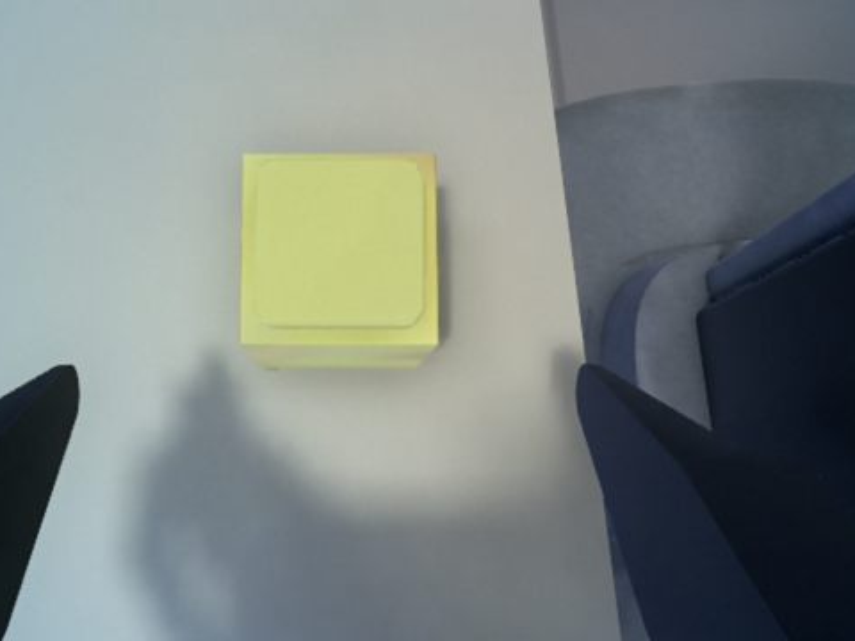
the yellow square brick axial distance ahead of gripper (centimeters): 2.6
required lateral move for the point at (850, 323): right
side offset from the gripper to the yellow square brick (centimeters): 0.4 left
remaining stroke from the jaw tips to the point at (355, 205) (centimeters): 2.7
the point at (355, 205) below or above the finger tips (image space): above
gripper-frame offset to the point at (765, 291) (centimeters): 22.1 right, then 12.7 down, then 30.7 forward
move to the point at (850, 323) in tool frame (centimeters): 21.3 right, then 10.3 down, then 22.1 forward
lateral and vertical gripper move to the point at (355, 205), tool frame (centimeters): 0.4 right, then 1.3 up
